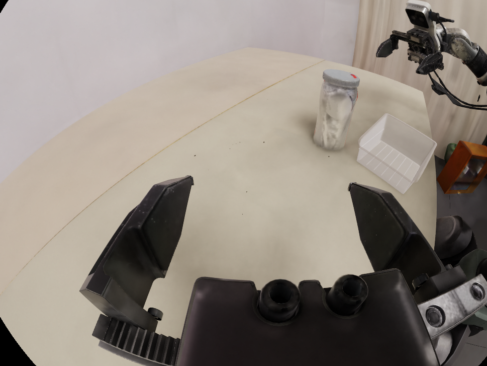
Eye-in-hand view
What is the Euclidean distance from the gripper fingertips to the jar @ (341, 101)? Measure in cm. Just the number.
18.6
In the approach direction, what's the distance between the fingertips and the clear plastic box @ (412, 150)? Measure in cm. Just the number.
16.2
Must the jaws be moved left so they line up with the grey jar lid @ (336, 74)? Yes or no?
No.
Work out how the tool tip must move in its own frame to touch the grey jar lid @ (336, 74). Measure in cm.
8.8 to the right, 5.5 up, 17.1 forward
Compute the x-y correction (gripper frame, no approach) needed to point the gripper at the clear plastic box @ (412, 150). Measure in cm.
23.6 to the right, 4.2 down
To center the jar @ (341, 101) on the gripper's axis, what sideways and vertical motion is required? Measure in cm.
9.3 to the right, 2.2 up
